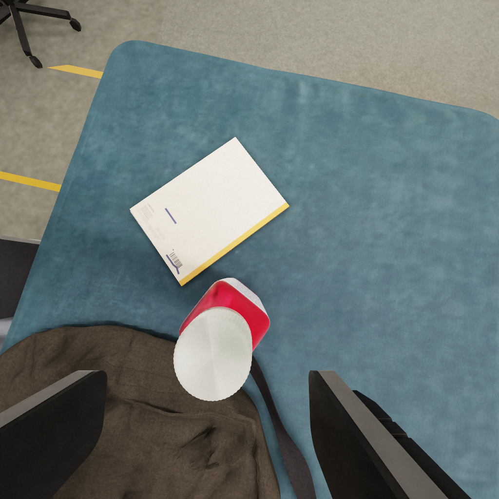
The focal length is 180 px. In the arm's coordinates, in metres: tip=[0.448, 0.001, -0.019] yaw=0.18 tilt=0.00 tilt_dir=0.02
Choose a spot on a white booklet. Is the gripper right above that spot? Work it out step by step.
White booklet: pixel (237, 196)
Where the gripper would land: (223, 354)
Gap right in the picture ≈ -0.005 m (as if seen from straight overhead; perspective puts the point's pixel right of the landing spot)
Gap up in the picture ≈ 0.162 m
Picture right, in the arm's axes = (cos(yaw), sin(yaw)) = (cos(0.18), sin(0.18)) = (0.984, 0.179)
Picture up, in the arm's axes = (-sin(yaw), cos(yaw)) = (-0.179, 0.984)
Move = gap right × picture right + gap up × picture up = -0.005 × (0.984, 0.179) + 0.162 × (-0.179, 0.984) = (-0.034, 0.159) m
Goal = tip + move = (0.448, 0.001) + (-0.034, 0.159) = (0.414, 0.160) m
Length of the move = √((-0.034)² + 0.159²) = 0.163 m
Lined up (within 0.02 m)? 0.163 ≥ 0.02, so no
